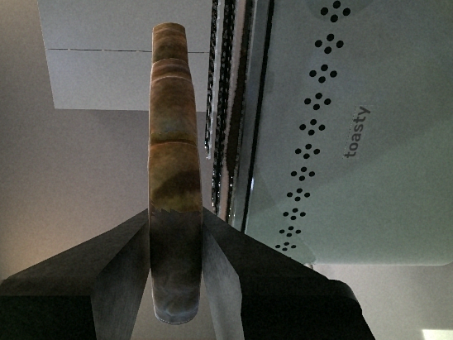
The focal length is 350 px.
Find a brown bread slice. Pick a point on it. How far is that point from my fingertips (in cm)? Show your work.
Where the fingertips would meet: pixel (177, 210), depth ~ 16.2 cm
Brown bread slice: pixel (174, 199), depth ~ 12.7 cm
Ahead = object depth - fingertip depth = 12.7 - 16.2 = -3.5 cm
Right of the fingertips ~ 0.0 cm
Down from the fingertips ~ -1.1 cm
Distance = sqrt(ahead**2 + right**2 + down**2) = sqrt((-3.5)**2 + 0.0**2 + (-1.1)**2) = 3.7 cm
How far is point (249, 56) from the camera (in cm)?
18.1
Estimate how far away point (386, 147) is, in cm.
20.1
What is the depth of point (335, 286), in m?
0.084
